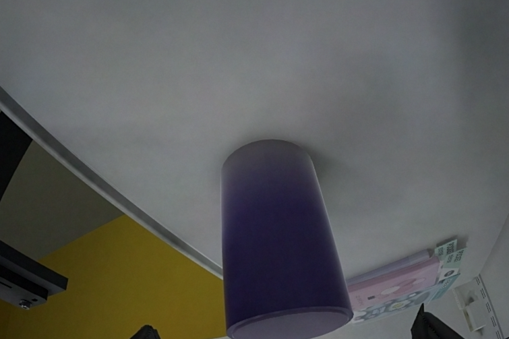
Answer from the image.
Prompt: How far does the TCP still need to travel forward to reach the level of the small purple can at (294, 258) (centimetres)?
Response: about 2.2 cm

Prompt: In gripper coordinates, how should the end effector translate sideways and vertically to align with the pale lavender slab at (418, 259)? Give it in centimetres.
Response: 13.7 cm to the right / 9.2 cm down

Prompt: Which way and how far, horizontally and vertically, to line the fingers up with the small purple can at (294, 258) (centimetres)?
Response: 0.3 cm to the right / 1.8 cm up

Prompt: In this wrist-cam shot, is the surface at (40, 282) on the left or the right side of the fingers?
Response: left

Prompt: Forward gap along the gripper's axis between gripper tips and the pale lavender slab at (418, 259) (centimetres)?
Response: about 15.0 cm

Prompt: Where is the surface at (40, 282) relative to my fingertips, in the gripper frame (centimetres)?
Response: 21.3 cm to the left / 7.5 cm down / 8.6 cm forward

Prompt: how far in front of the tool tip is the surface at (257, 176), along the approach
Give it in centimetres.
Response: about 5.9 cm

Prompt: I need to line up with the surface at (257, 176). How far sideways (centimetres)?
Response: 1.2 cm to the left

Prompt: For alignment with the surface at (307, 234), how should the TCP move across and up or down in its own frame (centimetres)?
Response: 0.8 cm to the right / 2.0 cm up

